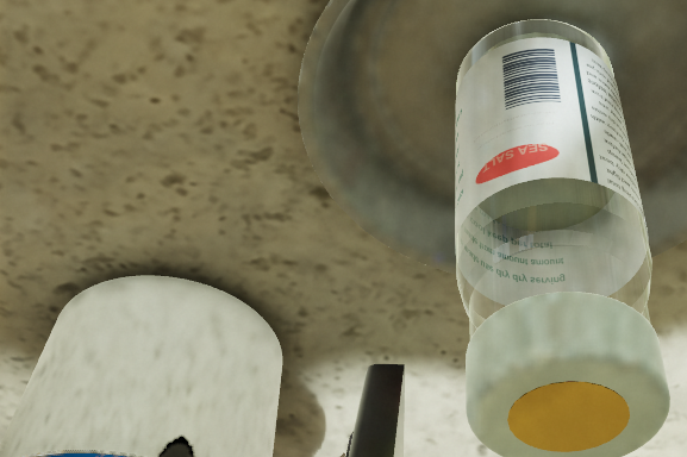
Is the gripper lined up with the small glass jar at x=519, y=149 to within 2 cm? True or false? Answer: false
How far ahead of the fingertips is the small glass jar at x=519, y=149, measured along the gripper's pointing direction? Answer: Roughly 6.2 cm.
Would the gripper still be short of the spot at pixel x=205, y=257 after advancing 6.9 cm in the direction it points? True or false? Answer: true
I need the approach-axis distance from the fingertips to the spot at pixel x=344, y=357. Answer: Approximately 19.6 cm.
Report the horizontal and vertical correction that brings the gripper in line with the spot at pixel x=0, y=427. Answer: 23.0 cm to the left and 12.5 cm down to line up with the spot at pixel x=0, y=427.
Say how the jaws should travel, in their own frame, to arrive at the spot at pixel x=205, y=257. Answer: The TCP reaches the spot at pixel x=205, y=257 after a tool-frame translation of 12.1 cm to the left, 3.0 cm down and 16.8 cm forward.
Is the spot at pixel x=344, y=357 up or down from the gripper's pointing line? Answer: For pointing at the spot at pixel x=344, y=357, the required vertical shift in the gripper's own frame is down.
